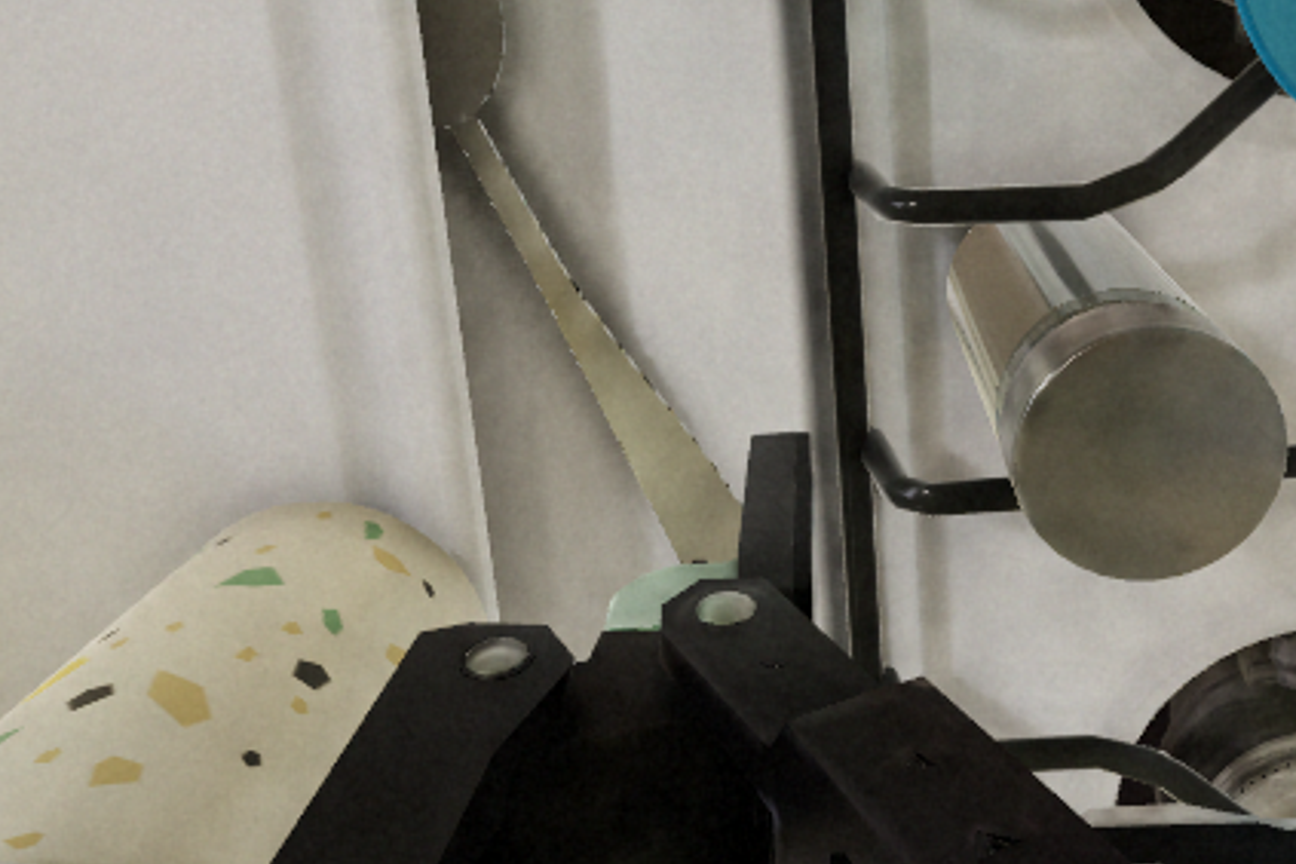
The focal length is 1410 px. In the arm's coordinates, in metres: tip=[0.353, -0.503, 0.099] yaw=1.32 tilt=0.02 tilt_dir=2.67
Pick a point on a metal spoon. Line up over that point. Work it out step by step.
Metal spoon: at (467, 1)
Where the gripper would land: (946, 198)
Gap right in the picture ~ -0.094 m
Gap up in the picture ~ 0.049 m
Picture right, in the arm's axes = (cos(yaw), sin(yaw)) = (cos(1.32), sin(1.32)) = (0.248, 0.969)
Picture up, in the arm's axes = (-sin(yaw), cos(yaw)) = (-0.969, 0.248)
Move = gap right * picture right + gap up * picture up = -0.094 * (0.248, 0.969) + 0.049 * (-0.969, 0.248) = (-0.071, -0.079) m
Goal = tip + move = (0.353, -0.503) + (-0.071, -0.079) = (0.282, -0.582) m
Distance to move = sqrt((-0.071)**2 + (-0.079)**2) = 0.106 m
Already lined up (within 0.02 m)? 0.106 >= 0.02, so no
